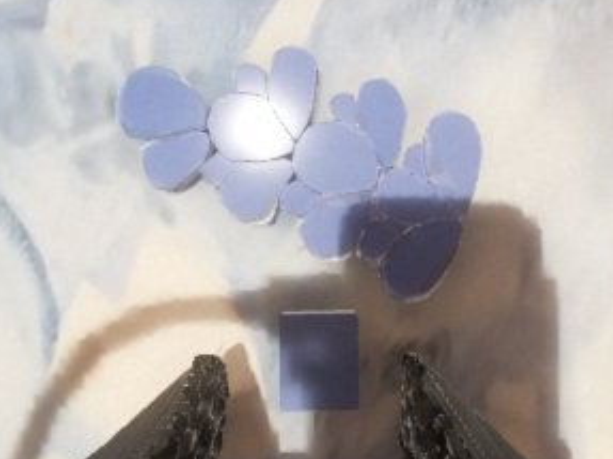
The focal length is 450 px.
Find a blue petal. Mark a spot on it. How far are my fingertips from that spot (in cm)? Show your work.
Where the fingertips would meet: at (312, 381), depth ≈ 9.5 cm
Blue petal: at (436, 248), depth ≈ 10.2 cm
Ahead = object depth - fingertip depth = 10.2 - 9.5 = 0.7 cm
Right of the fingertips ≈ 2.8 cm
Down from the fingertips ≈ -2.7 cm
Straight-line distance = √(ahead² + right² + down²) = √(0.7² + 2.8² + (-2.7)²) = 4.0 cm
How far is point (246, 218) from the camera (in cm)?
10.2
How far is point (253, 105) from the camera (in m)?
0.103
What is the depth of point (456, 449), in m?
0.061
